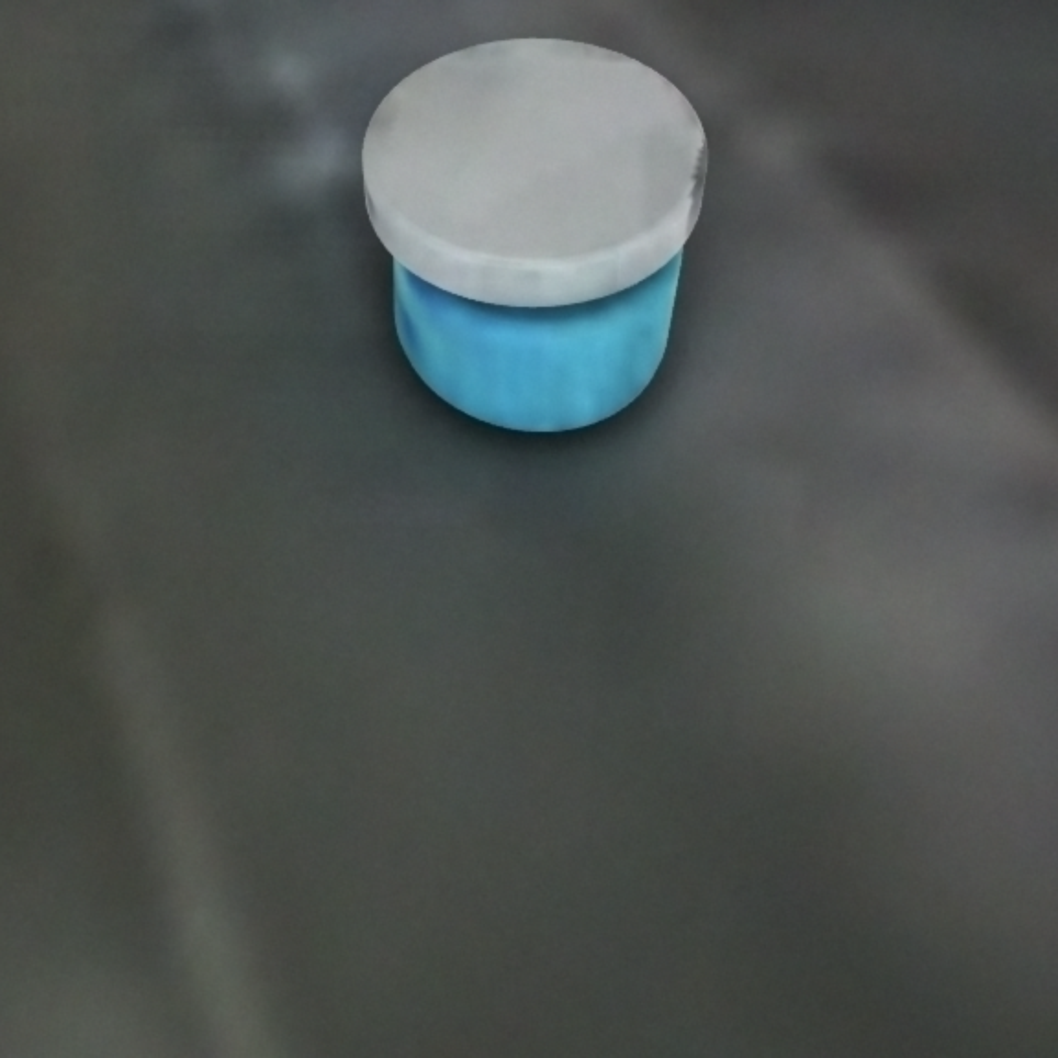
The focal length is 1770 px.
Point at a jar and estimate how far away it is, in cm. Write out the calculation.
Pixel: (480, 177)
Opposite edges: (472, 414), (565, 40)
Size in pixels = sqrt((565 - 472)^2 + (414 - 40)^2) = 385 px
True size: about 8.3 cm
Distance from the camera = focal length * true size / size in pixels = 1770 * 8.3 / 385 = 38.2 cm
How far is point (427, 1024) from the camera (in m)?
0.324
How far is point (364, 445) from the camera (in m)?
0.396
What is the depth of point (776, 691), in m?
0.352
